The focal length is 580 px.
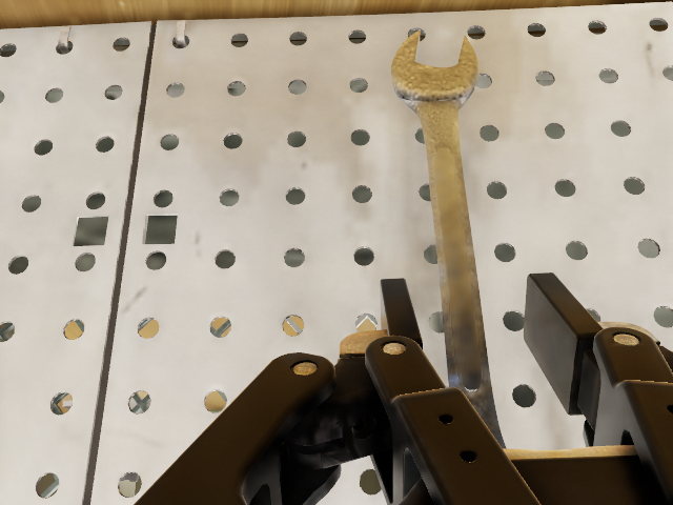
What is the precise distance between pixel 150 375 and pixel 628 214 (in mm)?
178

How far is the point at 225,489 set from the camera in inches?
3.36

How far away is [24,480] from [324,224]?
12.9 centimetres

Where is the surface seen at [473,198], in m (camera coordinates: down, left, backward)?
(-0.020, -0.051, -0.219)

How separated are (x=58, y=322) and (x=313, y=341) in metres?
0.090

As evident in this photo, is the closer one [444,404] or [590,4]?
[444,404]

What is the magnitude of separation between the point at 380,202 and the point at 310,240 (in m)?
0.030

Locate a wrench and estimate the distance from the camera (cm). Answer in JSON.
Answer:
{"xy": [471, 369], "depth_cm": 15.4}

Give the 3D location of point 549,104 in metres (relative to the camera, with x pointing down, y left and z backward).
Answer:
(-0.059, -0.085, -0.233)

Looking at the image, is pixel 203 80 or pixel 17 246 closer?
pixel 17 246

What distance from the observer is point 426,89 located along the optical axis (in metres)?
0.195

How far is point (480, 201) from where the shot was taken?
8.59 inches

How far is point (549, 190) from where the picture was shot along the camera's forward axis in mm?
218

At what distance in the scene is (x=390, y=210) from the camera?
21.8 cm

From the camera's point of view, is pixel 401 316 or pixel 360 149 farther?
pixel 360 149

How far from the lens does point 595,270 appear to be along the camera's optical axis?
0.674 feet

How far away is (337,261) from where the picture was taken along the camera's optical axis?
211 mm

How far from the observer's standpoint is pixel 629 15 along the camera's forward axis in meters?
0.248
